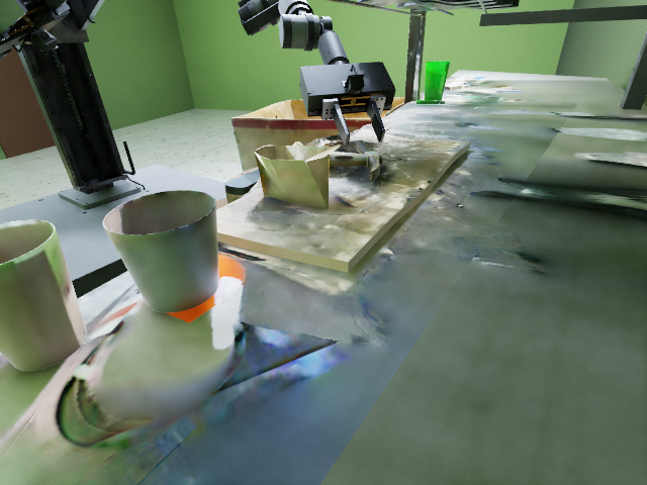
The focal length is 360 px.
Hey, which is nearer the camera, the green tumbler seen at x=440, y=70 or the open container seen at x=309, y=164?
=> the open container
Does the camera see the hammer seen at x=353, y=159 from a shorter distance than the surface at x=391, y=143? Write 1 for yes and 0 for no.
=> 1
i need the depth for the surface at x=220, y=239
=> 388 mm
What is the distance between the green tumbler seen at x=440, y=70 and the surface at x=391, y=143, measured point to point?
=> 532 mm
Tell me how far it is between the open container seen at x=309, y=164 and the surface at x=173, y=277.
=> 207 mm
